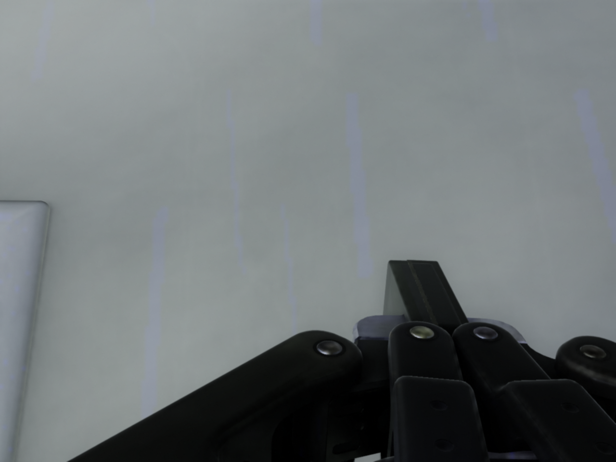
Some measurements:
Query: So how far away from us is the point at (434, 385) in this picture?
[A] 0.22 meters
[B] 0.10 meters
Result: B
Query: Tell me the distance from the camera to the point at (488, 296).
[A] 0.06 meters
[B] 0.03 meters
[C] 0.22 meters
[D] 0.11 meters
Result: C
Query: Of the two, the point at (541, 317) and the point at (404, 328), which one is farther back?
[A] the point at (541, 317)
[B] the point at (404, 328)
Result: A
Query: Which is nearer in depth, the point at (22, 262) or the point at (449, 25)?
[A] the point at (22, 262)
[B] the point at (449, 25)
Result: A
